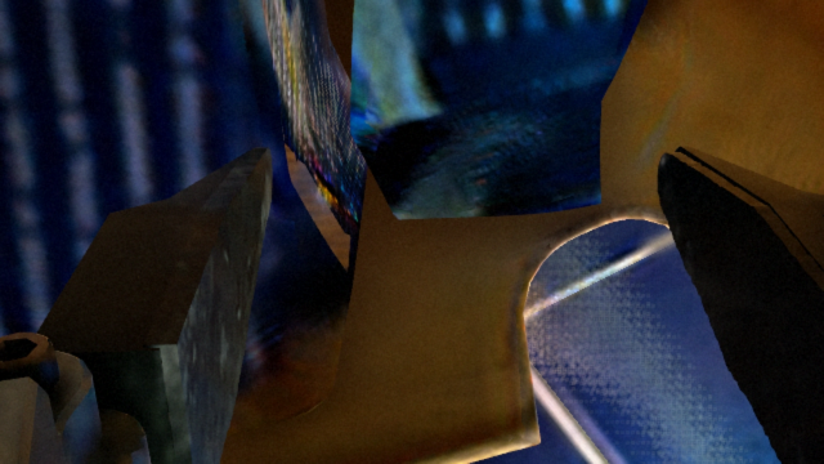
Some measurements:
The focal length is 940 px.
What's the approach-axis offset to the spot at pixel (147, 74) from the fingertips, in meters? 0.02 meters
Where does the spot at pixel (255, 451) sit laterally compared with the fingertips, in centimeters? left 4 centimeters
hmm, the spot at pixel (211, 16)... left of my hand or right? left
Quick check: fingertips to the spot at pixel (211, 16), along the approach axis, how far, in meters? 0.02 meters
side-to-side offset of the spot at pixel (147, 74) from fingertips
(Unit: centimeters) left 5 centimeters
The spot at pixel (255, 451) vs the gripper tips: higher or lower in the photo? lower
